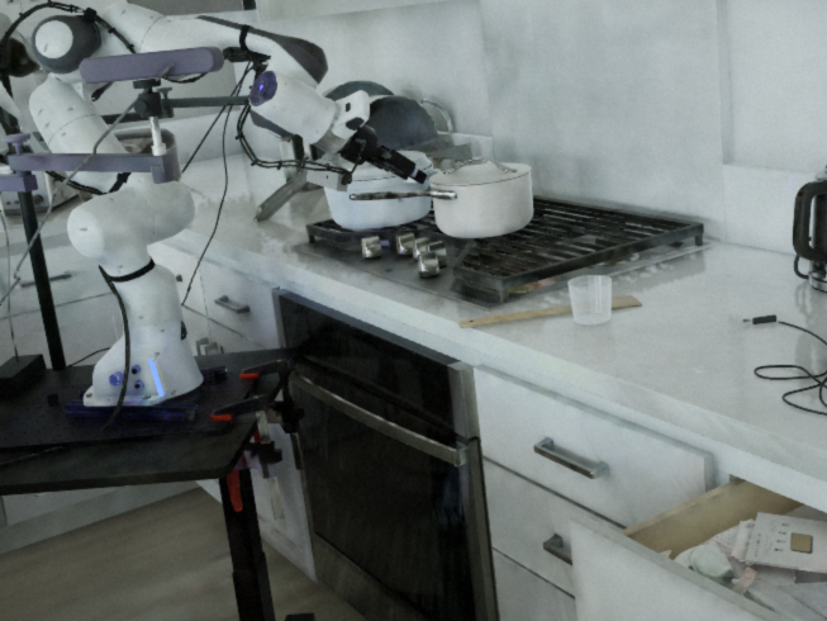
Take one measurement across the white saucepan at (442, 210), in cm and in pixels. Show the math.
Real size ≈ 9.9 cm
Opposite edges: (440, 183), (445, 232)
Size in pixels = √((445 - 440)² + (232 - 183)²) = 49 px
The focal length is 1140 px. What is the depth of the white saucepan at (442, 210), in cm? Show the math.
Depth = focal length · real size / size in pixels = 1140 · 9.9 / 49 = 230.3 cm
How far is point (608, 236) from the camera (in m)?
2.15
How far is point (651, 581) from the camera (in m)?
1.23
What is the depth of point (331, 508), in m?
2.52
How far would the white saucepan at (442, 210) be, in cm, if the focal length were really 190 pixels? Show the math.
Depth = focal length · real size / size in pixels = 190 · 9.9 / 49 = 38.4 cm
